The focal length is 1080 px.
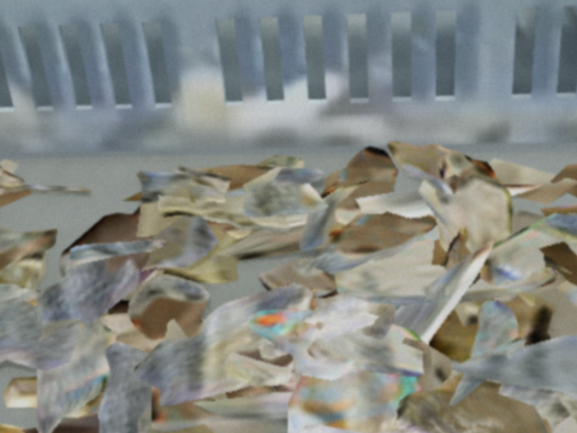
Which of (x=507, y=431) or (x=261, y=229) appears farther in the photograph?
(x=261, y=229)

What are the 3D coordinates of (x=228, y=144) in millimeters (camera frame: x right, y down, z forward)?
(-18, -21, 318)

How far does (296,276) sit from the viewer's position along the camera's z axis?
0.873ft

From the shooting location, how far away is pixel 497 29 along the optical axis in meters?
0.292

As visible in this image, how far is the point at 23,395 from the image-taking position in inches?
9.61

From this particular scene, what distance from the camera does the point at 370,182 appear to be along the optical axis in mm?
293

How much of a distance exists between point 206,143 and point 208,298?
70mm

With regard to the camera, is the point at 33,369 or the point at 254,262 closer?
the point at 33,369

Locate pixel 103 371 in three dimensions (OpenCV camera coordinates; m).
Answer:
(-0.043, 0.036, 0.247)

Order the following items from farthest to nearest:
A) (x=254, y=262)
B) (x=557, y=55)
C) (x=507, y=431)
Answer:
(x=557, y=55), (x=254, y=262), (x=507, y=431)

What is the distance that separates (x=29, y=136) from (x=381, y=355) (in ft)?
0.452

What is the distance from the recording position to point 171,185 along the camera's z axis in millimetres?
297

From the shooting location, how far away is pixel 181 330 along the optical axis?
0.255 metres

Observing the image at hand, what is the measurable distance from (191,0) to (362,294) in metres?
0.096

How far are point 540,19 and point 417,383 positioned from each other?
0.109 meters

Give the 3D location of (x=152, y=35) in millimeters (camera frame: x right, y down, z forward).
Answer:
(-49, -66, 392)

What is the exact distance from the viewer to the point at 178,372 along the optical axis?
0.244 metres

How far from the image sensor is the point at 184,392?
0.785 feet

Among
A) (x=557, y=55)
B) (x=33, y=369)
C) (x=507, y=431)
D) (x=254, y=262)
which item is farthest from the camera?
(x=557, y=55)

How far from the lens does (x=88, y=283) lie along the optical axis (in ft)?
0.883

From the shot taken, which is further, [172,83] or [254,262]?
[172,83]

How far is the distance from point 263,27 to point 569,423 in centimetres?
20.9
